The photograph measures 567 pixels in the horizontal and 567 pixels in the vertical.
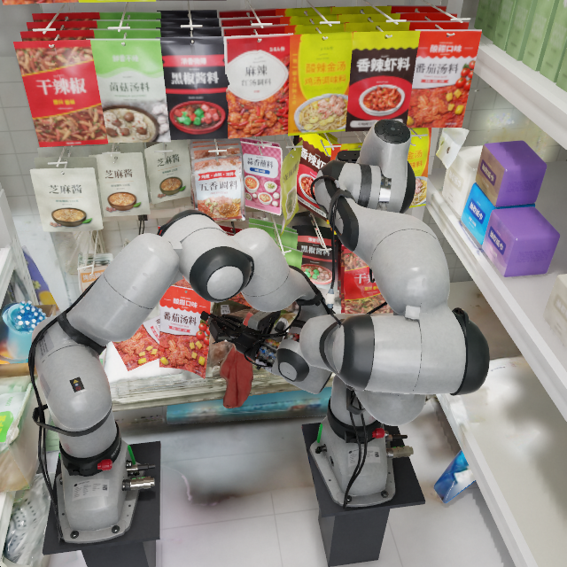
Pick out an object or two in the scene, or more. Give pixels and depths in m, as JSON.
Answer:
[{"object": "sesame dip packet", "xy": [126, 186], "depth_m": 1.480}, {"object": "spice packet", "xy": [223, 182], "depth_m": 1.459}]

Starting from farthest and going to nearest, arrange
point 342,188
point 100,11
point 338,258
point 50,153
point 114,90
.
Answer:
1. point 338,258
2. point 50,153
3. point 100,11
4. point 114,90
5. point 342,188

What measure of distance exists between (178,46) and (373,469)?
3.161ft

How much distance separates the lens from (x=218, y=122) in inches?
52.24

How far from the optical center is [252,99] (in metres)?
1.305

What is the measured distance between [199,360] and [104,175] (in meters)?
0.521

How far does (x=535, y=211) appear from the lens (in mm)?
1427

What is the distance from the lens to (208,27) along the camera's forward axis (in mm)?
1275

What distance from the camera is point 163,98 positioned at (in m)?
1.278

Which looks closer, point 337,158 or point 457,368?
point 457,368

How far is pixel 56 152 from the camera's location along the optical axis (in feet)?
4.785

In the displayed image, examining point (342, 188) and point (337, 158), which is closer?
point (342, 188)

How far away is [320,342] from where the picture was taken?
3.669 feet

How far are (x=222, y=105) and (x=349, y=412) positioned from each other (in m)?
0.704

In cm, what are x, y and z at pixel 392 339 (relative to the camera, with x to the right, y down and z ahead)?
(14.7, 7.5, 80.3)

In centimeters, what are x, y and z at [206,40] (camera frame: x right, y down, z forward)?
(-15.6, -49.6, 122.3)

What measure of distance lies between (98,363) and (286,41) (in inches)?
29.68

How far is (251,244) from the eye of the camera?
1120 millimetres
